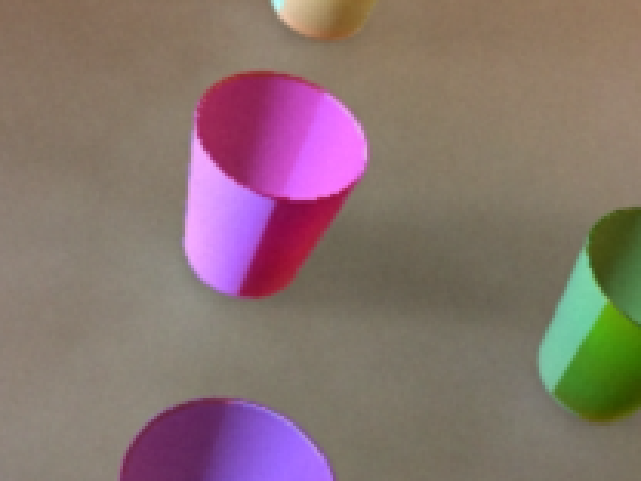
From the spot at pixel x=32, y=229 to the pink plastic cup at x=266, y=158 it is 11 cm.
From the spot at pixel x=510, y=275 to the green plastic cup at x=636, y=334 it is 12 cm.
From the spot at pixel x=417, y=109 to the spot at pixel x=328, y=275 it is 14 cm.
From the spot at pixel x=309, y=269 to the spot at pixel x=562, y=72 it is 24 cm.
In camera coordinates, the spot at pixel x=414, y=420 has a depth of 58 cm.
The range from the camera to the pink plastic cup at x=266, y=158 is 60 cm.
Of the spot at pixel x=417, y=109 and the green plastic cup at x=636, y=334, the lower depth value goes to the green plastic cup at x=636, y=334.
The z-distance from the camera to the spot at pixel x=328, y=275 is 62 cm.
